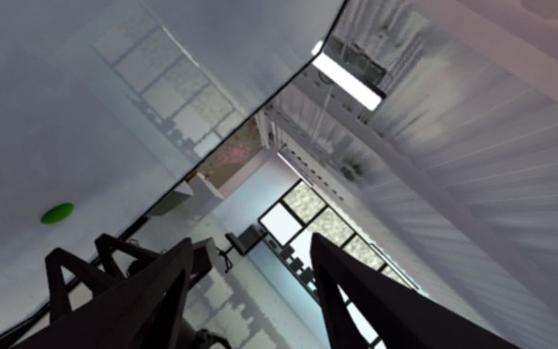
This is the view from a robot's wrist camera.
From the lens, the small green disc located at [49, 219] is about 0.201 m away.
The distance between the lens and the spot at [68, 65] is 0.115 m.
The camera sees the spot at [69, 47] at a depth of 0.109 m.
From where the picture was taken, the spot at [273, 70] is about 0.401 m away.
